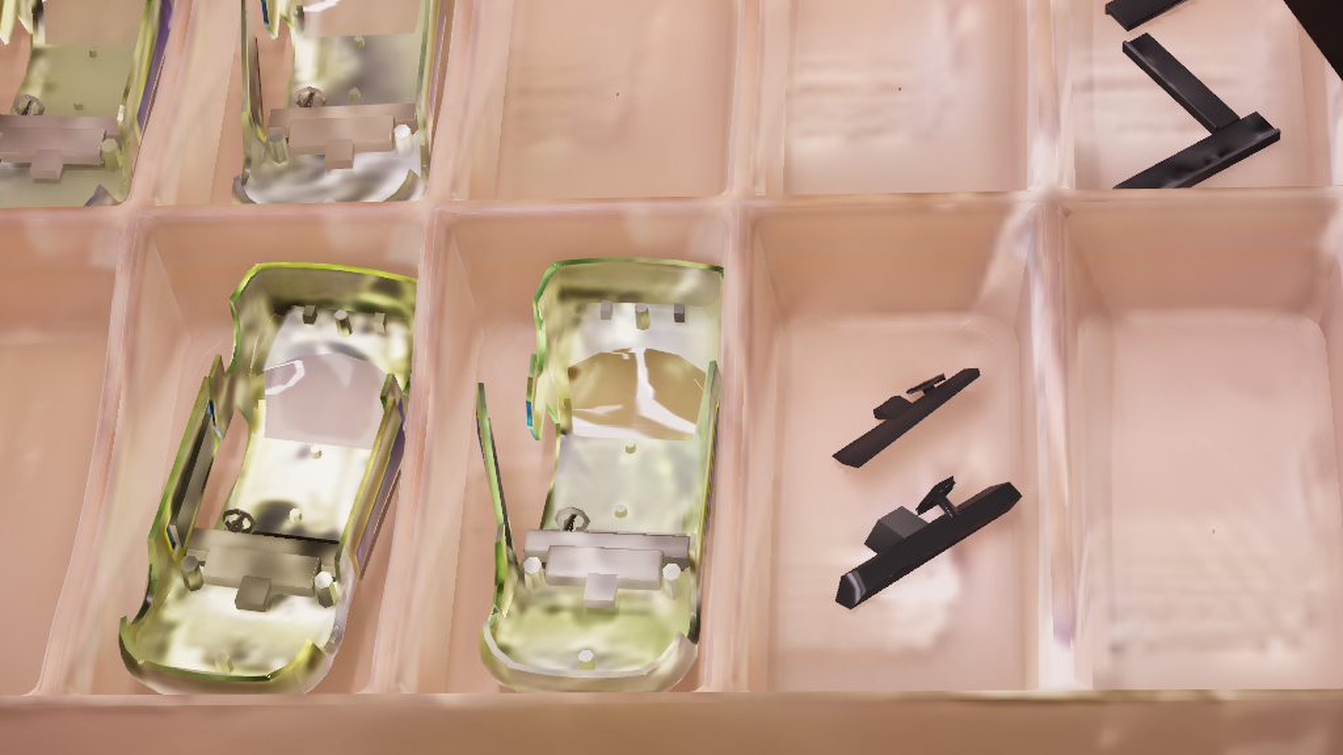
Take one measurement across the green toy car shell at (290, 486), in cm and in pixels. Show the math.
Real size ~ 5.4 cm
Edges: (178, 448), (384, 519)
Apparent size = sqrt((384 - 178)**2 + (519 - 448)**2) = 218 px
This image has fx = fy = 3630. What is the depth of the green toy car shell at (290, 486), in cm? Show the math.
Depth = focal length * real size / apparent size = 3630 * 5.4 / 218 = 89.9 cm
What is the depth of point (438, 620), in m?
0.891
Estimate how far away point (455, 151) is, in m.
0.955
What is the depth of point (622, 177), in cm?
99.6
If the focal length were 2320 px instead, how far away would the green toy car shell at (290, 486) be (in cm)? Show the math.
Depth = focal length * real size / apparent size = 2320 * 5.4 / 218 = 57.5 cm
